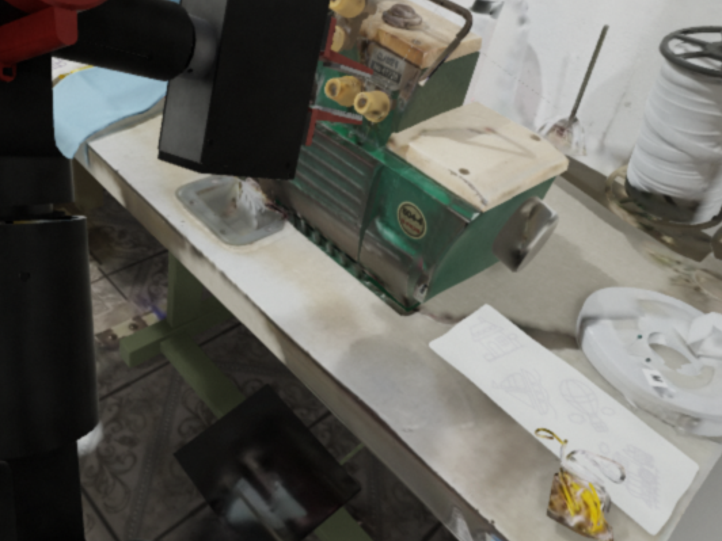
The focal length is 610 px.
Prompt: How far does the white round disc near 709,393 lie from the point of view of this shot?
A) 38 cm
B) 57 cm
Response: B

Prompt: how far between the white round disc near 709,393 and the large white spool near 700,137
A) 6 cm
B) 25 cm
C) 48 cm
D) 13 cm
Response: B

Prompt: Please report how much more distance separates the camera from the large white spool near 700,137 than from the thread scraps near 588,498.
A) 5 cm
B) 17 cm
C) 9 cm
D) 33 cm
Response: B

Prompt: what's the real distance the thread scraps near 588,498 to point 690,313
A) 28 cm
B) 15 cm
Response: A

